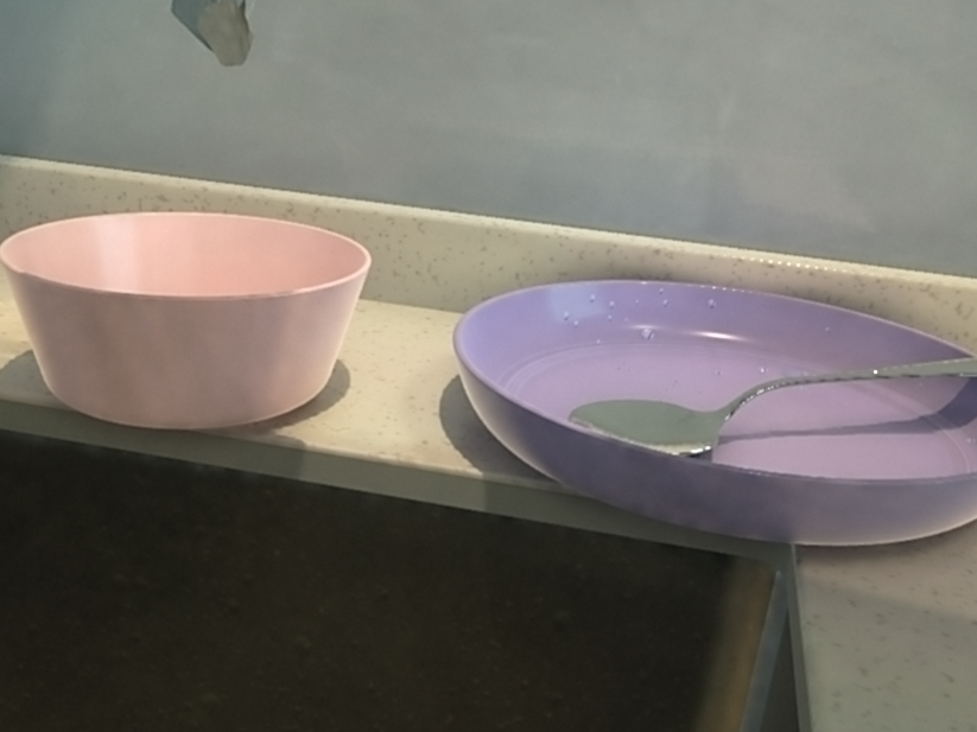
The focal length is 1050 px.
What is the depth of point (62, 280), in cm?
37.0
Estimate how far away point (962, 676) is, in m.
0.24
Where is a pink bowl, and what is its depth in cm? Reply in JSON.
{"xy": [278, 296], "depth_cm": 31.1}
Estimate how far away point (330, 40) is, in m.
0.48
